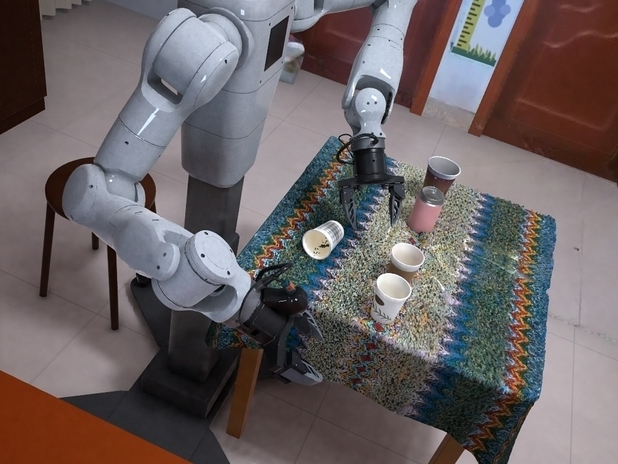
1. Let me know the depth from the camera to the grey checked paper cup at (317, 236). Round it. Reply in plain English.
Maybe 1.4m.
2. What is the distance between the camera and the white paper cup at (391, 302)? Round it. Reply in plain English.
1.2m, roughly.
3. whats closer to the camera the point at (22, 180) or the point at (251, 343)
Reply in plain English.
Closer: the point at (251, 343)
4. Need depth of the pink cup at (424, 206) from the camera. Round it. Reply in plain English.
It's roughly 1.5m from the lens.
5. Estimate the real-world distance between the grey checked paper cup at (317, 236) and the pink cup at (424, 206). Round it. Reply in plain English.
Somewhere around 0.3m.
